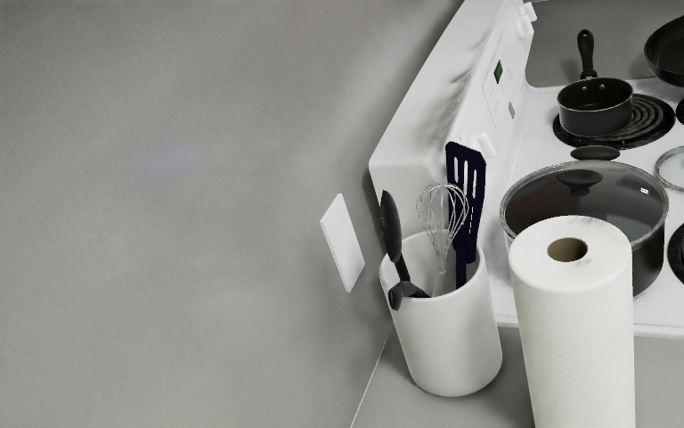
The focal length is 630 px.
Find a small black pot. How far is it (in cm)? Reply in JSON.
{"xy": [611, 104], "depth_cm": 130.1}
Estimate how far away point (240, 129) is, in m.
0.618
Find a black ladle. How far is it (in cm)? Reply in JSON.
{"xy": [391, 243], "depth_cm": 67.4}
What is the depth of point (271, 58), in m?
0.667
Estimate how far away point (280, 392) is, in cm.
69.0
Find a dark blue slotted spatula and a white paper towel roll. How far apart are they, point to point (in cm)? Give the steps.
Dark blue slotted spatula: at (461, 248), depth ≈ 80.3 cm
White paper towel roll: at (589, 387), depth ≈ 63.4 cm
Gap in the image plane ≈ 16.3 cm
Depth gap = 80.3 - 63.4 = 16.9 cm
Straight-line distance = √(gap in the image plane² + depth gap²) = √(16.3² + 16.9²) = 23.5 cm
